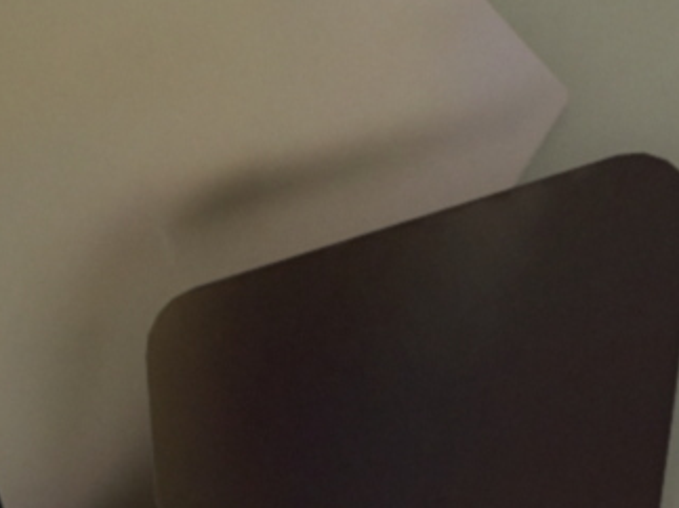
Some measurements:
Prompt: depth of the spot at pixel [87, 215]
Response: roughly 137 mm

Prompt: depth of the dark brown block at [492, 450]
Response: roughly 120 mm

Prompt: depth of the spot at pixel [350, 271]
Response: roughly 125 mm

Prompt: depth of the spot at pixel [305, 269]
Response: roughly 125 mm

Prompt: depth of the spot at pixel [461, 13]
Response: roughly 140 mm

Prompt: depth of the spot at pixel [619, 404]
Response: roughly 121 mm

